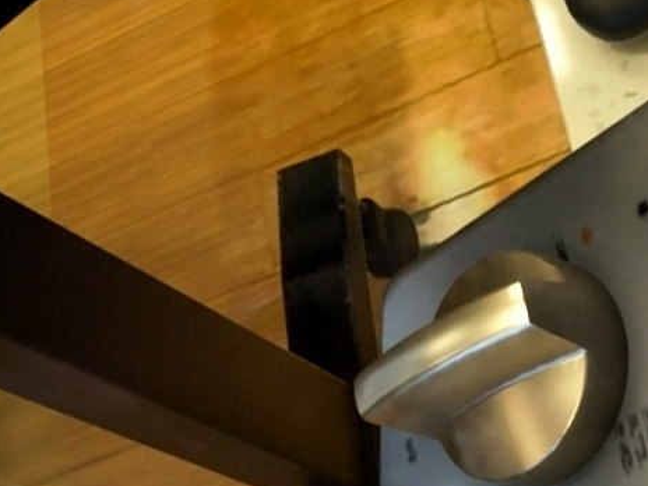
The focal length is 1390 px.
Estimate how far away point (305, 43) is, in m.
1.641
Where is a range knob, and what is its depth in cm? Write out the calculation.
Location: (549, 384)
Endpoints: (444, 448), (607, 287)
Size in pixels = sqrt((607 - 444)^2 + (448 - 287)^2) = 229 px
Actual size: about 5.3 cm
Depth = focal length * actual size / size in pixels = 1390 * 5.3 / 229 = 32.2 cm
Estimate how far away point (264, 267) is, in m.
1.542
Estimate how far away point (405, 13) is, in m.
1.594
